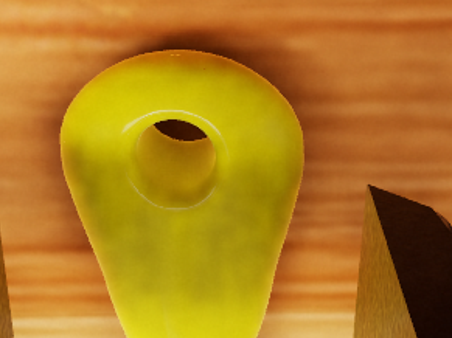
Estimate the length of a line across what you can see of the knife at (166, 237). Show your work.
True span: about 2.7 cm
Opposite edges: (88, 237), (285, 237)
Apparent span = 285 - 88 = 197 px
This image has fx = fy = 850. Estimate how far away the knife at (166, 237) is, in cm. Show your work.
Distance = focal length * true span / apparent span = 850 * 2.7 / 197 = 11.6 cm
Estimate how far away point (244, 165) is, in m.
0.106
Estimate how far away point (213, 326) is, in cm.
11.6
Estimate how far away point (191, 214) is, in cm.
10.8
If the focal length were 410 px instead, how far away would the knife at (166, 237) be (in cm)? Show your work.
Distance = focal length * true span / apparent span = 410 * 2.7 / 197 = 5.6 cm
